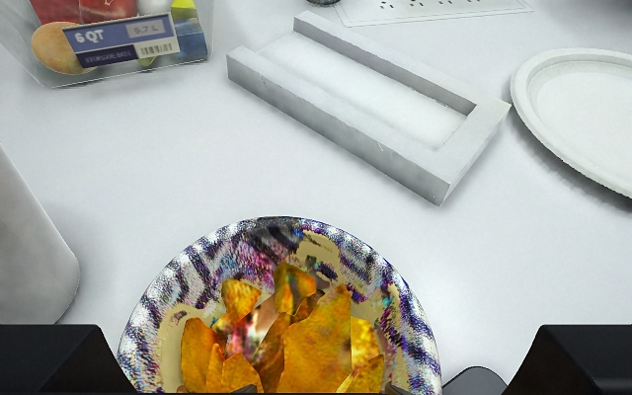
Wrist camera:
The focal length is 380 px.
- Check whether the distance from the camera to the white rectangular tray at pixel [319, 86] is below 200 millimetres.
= no
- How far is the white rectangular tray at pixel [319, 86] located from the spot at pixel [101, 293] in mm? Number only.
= 234
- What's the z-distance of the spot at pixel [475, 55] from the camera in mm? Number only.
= 404
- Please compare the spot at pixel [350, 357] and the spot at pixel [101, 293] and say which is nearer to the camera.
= spot at pixel [350, 357]
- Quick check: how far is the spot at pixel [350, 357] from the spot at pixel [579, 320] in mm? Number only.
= 146
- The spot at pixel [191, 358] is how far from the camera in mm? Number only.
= 191
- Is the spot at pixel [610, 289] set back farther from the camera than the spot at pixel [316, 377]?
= yes
